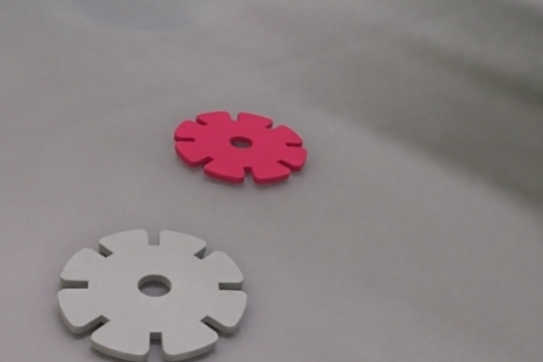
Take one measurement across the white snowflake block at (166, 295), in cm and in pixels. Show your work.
Actual size ≈ 3.2 cm
Edges: (57, 295), (247, 295)
Size in the image = 247 - 57 = 190 px
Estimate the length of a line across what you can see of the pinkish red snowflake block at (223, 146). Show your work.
Actual size ≈ 3.2 cm
Edges: (175, 144), (306, 151)
Size in the image = √((306 - 175)² + (151 - 144)²) = 131 px
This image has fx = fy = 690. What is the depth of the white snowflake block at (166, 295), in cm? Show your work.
Depth = focal length × actual size / size in the image = 690 × 3.2 / 190 = 11.6 cm
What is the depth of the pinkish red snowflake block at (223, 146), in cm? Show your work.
Depth = focal length × actual size / size in the image = 690 × 3.2 / 131 = 16.9 cm
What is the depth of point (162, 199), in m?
0.147
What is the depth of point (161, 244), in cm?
12.9
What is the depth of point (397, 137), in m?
0.187
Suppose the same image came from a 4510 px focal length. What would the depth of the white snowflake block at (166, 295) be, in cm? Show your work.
Depth = focal length × actual size / size in the image = 4510 × 3.2 / 190 = 76.0 cm
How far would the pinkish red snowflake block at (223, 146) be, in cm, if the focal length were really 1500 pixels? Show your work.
Depth = focal length × actual size / size in the image = 1500 × 3.2 / 131 = 36.6 cm
